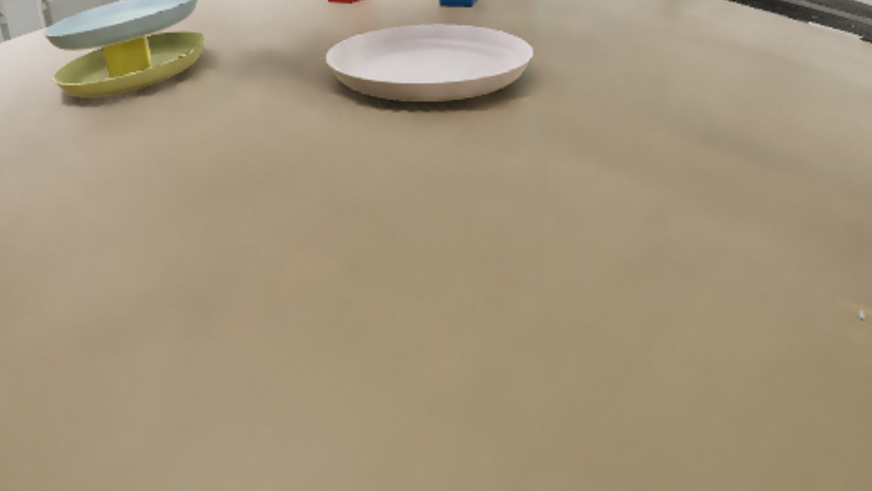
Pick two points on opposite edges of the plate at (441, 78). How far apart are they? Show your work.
Physical span ≈ 18.2 cm
Opposite edges: (326, 63), (529, 63)
Span in the image = 529 − 326 = 203 px
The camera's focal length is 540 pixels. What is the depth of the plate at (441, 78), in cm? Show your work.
Distance from the camera = focal length × physical span ÷ span in the image = 540 × 18.2 ÷ 203 = 48.4 cm
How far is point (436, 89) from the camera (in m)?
0.400
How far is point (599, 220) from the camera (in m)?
0.269
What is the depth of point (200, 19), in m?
0.817
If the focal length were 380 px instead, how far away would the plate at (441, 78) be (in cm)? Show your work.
Distance from the camera = focal length × physical span ÷ span in the image = 380 × 18.2 ÷ 203 = 34.1 cm
